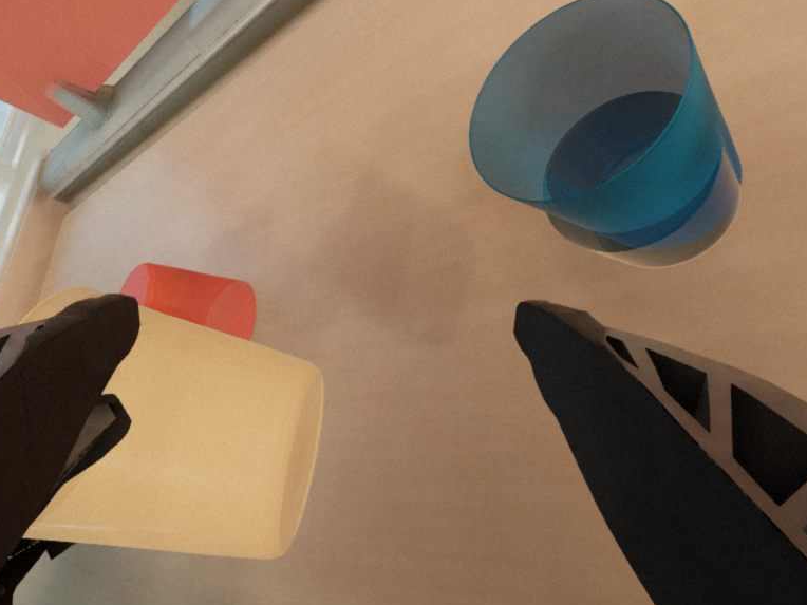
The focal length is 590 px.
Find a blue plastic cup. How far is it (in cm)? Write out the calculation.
Pixel: (585, 73)
Opposite edges: (549, 14), (649, 268)
Size in the image = √((649 − 549)² + (268 − 14)²) = 273 px
Real size ≈ 10.2 cm
Distance from the camera = focal length × real size / size in the image = 590 × 10.2 / 273 = 22.0 cm
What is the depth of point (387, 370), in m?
0.33
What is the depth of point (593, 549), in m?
0.22
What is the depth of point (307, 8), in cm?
59.2
